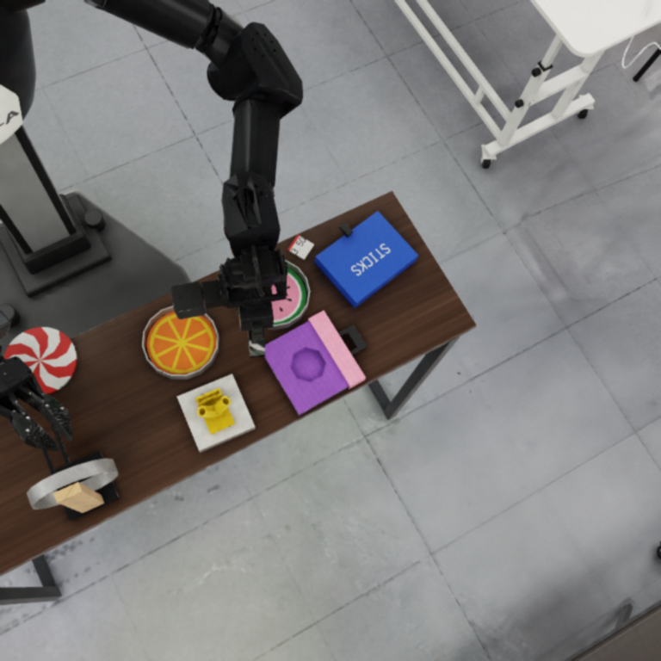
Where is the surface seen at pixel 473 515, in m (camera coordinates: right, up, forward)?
(0.435, -0.563, 2.297)

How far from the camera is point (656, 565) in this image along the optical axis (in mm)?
2300

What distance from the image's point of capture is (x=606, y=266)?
2.610m

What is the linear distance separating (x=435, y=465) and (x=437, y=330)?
93.1cm

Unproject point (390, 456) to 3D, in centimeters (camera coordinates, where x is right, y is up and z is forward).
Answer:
(18.4, -38.8, 233.1)

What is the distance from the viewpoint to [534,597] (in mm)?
2237

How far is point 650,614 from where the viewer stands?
1.547m

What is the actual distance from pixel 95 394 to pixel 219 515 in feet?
3.060

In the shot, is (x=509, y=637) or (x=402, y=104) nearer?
(x=509, y=637)

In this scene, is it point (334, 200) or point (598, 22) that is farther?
point (334, 200)

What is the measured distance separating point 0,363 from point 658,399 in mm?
2030

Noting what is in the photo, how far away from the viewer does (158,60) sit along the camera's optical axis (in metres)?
2.709

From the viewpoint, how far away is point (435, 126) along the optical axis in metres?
2.726

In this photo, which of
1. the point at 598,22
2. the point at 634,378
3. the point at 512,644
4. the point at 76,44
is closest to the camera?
the point at 598,22

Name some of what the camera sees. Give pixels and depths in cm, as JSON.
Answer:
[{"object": "white table", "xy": [592, 26], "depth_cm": 204.6}, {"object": "ring", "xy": [82, 471], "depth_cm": 118.7}, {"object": "plinth", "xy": [196, 429], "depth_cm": 138.2}, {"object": "blue box", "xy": [348, 268], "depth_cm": 150.0}]

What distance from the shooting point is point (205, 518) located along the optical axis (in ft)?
7.294

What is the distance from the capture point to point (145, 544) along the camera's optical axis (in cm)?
218.5

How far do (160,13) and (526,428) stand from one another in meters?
1.731
